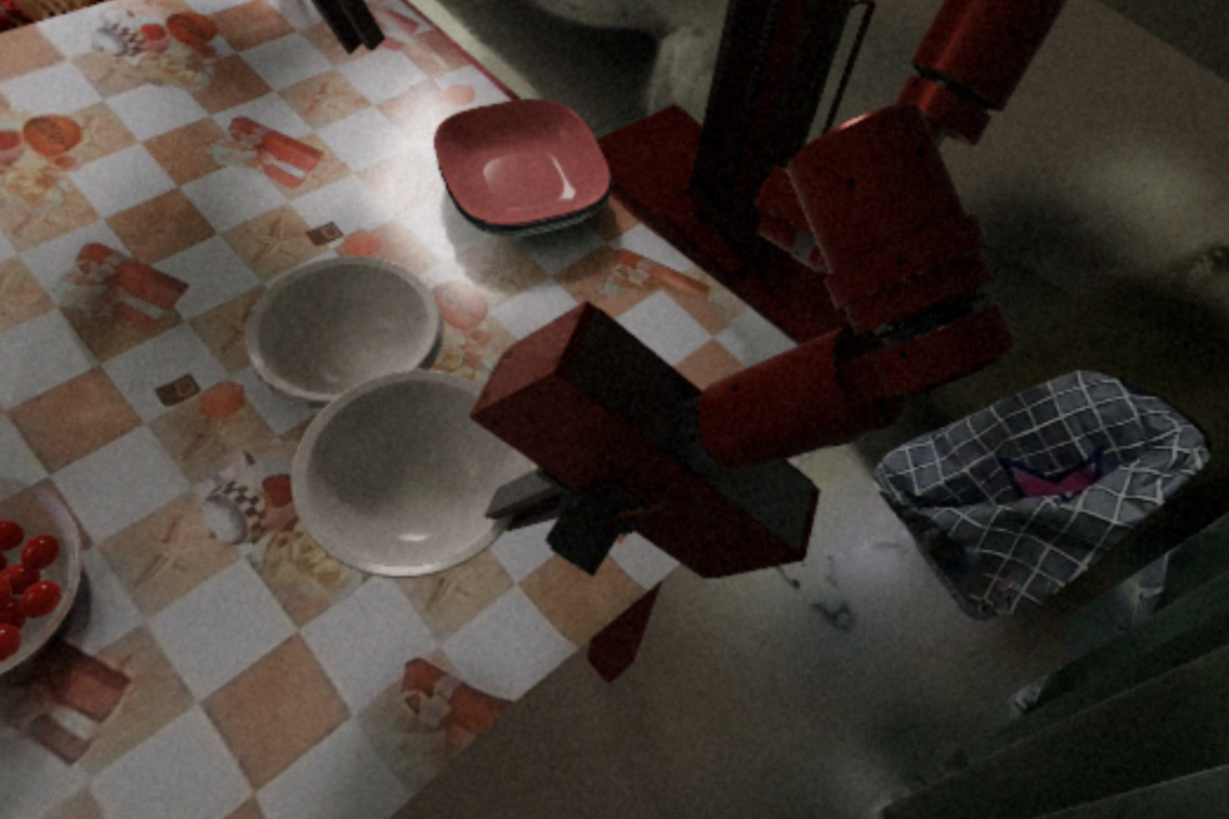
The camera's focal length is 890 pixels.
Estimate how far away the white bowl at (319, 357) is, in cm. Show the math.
Actual size ≈ 13.6 cm
Opposite edges: (250, 358), (431, 290)
Size in pixels = √((431 - 250)² + (358 - 290)²) = 193 px
Distance from the camera = focal length · actual size / size in pixels = 890 · 13.6 / 193 = 62.7 cm
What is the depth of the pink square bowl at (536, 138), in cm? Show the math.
Actual size ≈ 14.5 cm
Opposite edges: (445, 180), (596, 142)
Size in pixels = √((596 - 445)² + (180 - 142)²) = 156 px
Distance from the camera = focal length · actual size / size in pixels = 890 · 14.5 / 156 = 82.7 cm
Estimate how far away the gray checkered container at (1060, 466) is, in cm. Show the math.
Actual size ≈ 37.7 cm
Opposite edges: (924, 557), (1160, 396)
Size in pixels = √((1160 - 924)² + (557 - 396)²) = 286 px
Distance from the camera = focal length · actual size / size in pixels = 890 · 37.7 / 286 = 117.3 cm
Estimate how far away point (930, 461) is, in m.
1.30
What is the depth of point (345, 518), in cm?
54.3
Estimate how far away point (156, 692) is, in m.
0.56
